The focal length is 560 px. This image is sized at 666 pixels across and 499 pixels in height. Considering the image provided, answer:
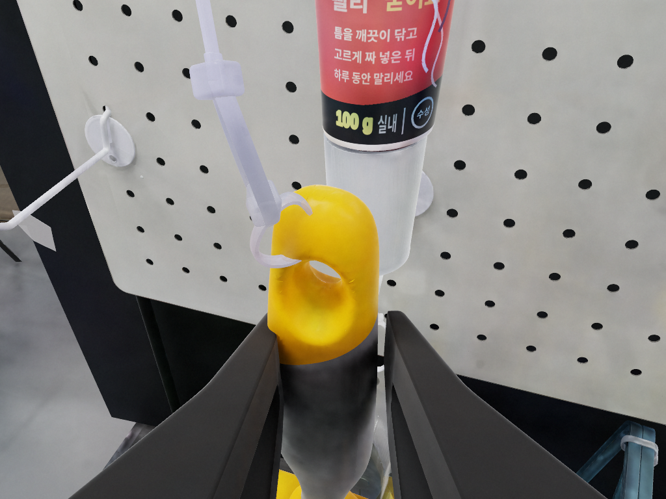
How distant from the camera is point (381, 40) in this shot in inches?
5.79

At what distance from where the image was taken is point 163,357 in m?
0.507

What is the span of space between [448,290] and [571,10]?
6.37 inches

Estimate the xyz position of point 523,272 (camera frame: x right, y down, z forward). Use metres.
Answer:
(0.103, 0.012, 0.304)

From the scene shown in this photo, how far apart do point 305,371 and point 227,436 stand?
0.118 ft

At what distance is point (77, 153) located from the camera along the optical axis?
14.02 inches

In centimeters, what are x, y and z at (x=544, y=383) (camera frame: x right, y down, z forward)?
(13.2, 8.4, 35.1)

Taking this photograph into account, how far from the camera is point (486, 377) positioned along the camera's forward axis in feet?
1.193

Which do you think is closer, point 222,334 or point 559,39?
point 559,39

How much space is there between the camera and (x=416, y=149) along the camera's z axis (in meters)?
0.174

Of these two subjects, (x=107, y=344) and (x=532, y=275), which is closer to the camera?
(x=532, y=275)

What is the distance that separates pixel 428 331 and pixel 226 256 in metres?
0.140

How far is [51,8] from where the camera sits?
0.296 meters

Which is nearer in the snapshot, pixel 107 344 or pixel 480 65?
pixel 480 65

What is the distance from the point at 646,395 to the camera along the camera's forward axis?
0.331m

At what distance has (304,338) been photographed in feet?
0.313

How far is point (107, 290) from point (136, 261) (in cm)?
11.7
